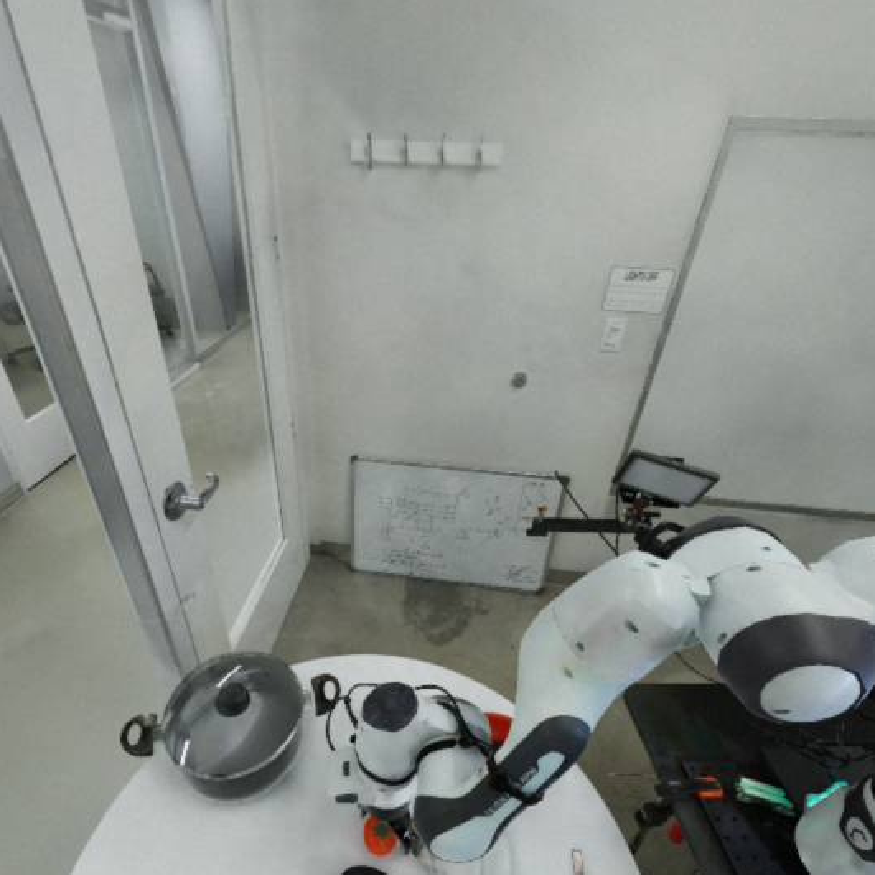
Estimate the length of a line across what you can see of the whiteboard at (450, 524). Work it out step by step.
Actual size ≈ 89.8 cm
Opposite edges: (351, 515), (556, 535)
Size in pixels = √((556 - 351)² + (535 - 515)²) = 206 px
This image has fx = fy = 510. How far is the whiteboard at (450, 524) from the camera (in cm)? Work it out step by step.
Distance from the camera = focal length · actual size / size in pixels = 510 · 89.8 / 206 = 222.3 cm
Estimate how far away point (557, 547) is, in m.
2.269
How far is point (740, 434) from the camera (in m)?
1.855
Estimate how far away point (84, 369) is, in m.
0.861
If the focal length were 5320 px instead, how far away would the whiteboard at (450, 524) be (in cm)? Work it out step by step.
Distance from the camera = focal length · actual size / size in pixels = 5320 · 89.8 / 206 = 2319.1 cm
